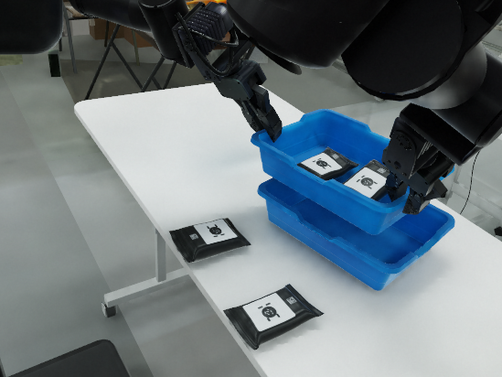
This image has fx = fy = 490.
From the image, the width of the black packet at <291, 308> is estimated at 7 centimetres.
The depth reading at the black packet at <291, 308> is 76 centimetres.
